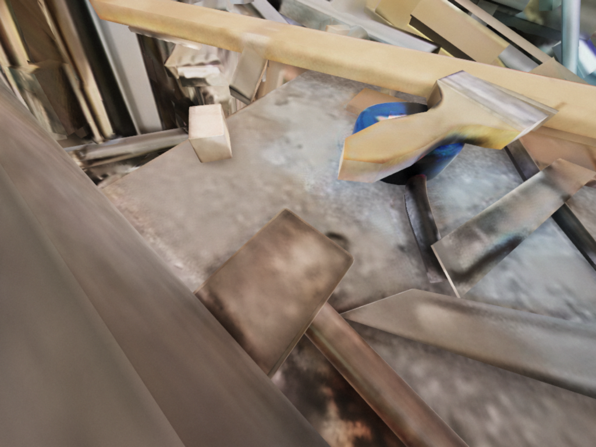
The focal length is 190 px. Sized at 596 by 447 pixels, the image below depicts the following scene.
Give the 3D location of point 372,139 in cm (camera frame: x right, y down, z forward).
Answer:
(3.6, -4.0, 9.2)

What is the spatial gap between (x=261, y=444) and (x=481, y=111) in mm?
188

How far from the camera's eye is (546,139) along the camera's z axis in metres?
0.166

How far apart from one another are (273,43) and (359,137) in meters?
0.193

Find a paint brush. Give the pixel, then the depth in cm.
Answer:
[452, 106], 12.2 cm

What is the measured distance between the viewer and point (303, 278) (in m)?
0.075

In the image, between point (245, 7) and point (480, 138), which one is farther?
point (245, 7)

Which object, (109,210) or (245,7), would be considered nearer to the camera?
(109,210)

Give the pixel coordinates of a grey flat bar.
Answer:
(465, 259)

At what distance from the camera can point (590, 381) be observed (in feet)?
0.222

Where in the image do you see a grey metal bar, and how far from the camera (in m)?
[445, 320], 0.086 m

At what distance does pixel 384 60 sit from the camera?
180 millimetres

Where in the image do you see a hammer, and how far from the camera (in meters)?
[300,264], 0.078 meters

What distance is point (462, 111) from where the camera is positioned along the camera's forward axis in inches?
4.72

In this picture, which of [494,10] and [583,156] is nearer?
[583,156]

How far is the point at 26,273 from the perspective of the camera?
22mm

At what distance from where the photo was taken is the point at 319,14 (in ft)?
0.879

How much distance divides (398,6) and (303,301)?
1.127ft

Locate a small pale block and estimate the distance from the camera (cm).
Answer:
[209,145], 13.6 cm

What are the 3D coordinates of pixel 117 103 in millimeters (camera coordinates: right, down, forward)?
(-486, -324, 514)

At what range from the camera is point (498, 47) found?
20.4 cm
